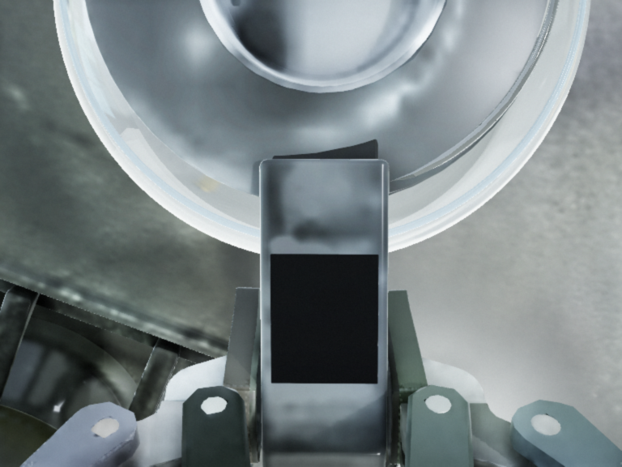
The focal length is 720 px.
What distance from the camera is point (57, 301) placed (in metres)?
0.300

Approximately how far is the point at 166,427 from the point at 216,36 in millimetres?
75

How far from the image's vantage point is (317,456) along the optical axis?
145 mm

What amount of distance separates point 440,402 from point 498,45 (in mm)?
70

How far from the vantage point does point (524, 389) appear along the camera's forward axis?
0.301 meters

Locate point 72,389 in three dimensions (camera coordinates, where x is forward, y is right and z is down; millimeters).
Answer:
(362, -120, 78)

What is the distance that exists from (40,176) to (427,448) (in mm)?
192

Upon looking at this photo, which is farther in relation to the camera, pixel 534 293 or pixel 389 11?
pixel 534 293

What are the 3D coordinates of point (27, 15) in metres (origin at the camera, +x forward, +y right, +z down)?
(0.244, -0.096, -0.073)

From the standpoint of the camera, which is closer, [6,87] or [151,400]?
[6,87]

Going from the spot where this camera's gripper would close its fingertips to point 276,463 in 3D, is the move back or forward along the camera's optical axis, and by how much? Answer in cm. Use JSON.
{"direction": "back", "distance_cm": 3.5}

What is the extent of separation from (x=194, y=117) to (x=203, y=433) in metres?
0.060

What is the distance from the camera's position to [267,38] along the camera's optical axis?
15.2cm

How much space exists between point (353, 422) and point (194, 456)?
34 millimetres

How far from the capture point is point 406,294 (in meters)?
0.172

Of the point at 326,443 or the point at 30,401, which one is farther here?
the point at 30,401

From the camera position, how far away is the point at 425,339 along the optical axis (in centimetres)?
29.2

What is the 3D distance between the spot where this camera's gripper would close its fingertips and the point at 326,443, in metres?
0.042

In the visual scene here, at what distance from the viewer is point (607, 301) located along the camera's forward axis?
0.287 m

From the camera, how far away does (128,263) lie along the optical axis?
27.8 cm

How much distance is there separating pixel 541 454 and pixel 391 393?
32 mm

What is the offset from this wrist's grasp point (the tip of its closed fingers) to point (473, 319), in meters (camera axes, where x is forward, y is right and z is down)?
(0.108, 0.062, 0.013)

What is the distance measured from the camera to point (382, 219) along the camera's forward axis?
14.0 cm

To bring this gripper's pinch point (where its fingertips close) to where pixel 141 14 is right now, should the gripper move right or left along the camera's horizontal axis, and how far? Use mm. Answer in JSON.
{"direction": "left", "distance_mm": 35}

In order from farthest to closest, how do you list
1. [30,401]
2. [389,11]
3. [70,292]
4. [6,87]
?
1. [30,401]
2. [70,292]
3. [6,87]
4. [389,11]

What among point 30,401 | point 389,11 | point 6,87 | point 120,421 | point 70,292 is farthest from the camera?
point 30,401

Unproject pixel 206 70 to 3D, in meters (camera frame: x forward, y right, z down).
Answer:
(0.140, -0.020, -0.032)
